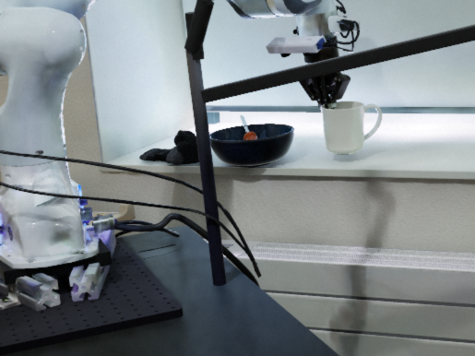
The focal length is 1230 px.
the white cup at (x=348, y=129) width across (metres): 0.12
